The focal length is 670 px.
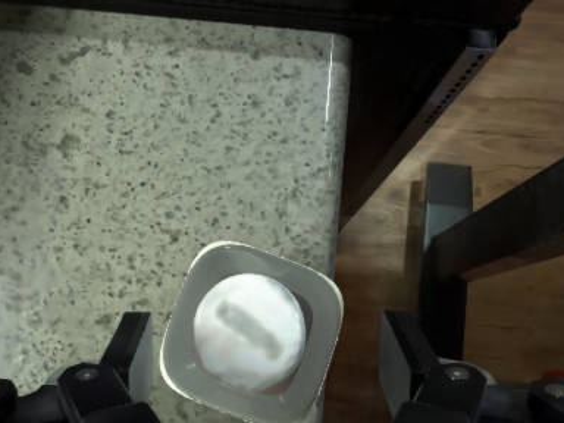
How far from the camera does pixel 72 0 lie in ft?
1.353

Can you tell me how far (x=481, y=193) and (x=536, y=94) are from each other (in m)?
0.231

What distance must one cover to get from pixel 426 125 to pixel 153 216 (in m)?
0.284

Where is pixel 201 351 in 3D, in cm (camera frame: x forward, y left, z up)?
(17.7, 2.1, -3.7)

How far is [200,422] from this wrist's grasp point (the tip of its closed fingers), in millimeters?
214

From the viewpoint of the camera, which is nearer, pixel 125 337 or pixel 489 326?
pixel 125 337

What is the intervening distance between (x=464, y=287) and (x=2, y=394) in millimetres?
1108

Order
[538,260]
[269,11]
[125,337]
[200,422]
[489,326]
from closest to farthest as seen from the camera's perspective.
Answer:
[125,337], [200,422], [269,11], [538,260], [489,326]

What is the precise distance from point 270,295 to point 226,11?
10.71 inches

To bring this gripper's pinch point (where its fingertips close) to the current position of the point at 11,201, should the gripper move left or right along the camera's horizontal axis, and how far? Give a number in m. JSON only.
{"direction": "left", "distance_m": 0.160}

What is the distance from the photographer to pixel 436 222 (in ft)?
3.898

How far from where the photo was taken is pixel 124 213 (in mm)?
400

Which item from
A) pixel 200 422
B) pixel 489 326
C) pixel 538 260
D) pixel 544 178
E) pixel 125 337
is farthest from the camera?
pixel 489 326

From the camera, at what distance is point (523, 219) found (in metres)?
0.764

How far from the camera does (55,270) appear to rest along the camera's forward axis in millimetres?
393

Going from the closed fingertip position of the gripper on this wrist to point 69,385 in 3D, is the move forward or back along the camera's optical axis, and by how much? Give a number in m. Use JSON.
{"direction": "back", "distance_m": 0.058}

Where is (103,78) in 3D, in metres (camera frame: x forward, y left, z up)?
(0.415, 0.111, 0.083)

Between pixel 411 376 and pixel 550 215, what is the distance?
0.598m

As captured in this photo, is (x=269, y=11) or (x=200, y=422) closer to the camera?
(x=200, y=422)

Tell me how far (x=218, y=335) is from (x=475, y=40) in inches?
12.73

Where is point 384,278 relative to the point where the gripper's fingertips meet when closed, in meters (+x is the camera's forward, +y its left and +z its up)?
(1.073, -0.195, -0.090)

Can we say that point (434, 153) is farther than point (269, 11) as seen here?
Yes

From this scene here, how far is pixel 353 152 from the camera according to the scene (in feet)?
2.231

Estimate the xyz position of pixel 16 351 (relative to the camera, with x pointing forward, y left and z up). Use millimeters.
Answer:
(384, 154, -82)

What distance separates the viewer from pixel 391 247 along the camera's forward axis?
1274 mm

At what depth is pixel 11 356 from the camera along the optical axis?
38.3cm

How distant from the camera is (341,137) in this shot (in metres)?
0.419
